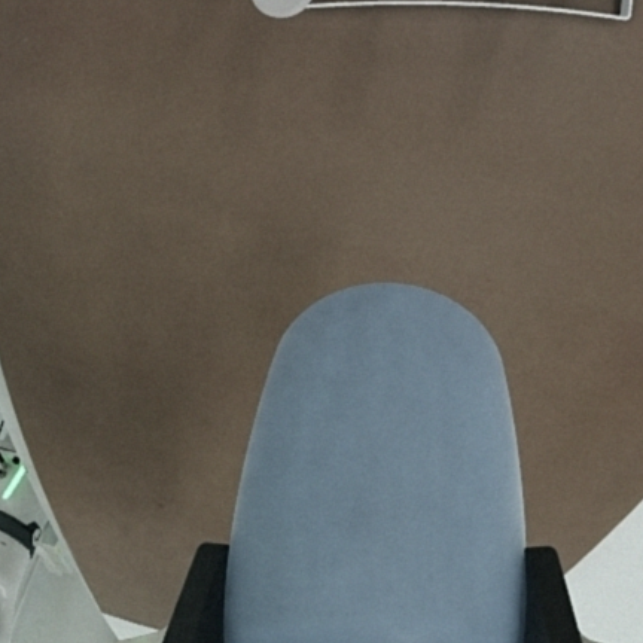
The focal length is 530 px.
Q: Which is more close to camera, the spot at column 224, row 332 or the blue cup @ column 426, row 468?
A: The blue cup @ column 426, row 468.
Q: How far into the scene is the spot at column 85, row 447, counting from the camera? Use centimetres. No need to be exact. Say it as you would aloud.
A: Sixty-one centimetres.
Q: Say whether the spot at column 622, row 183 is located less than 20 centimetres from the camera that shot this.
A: Nope.
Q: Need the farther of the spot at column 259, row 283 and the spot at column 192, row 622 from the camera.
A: The spot at column 259, row 283.
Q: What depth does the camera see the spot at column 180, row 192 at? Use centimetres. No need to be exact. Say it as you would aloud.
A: Thirty-nine centimetres.
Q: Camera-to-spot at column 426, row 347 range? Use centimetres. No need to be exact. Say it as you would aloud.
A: Thirteen centimetres.
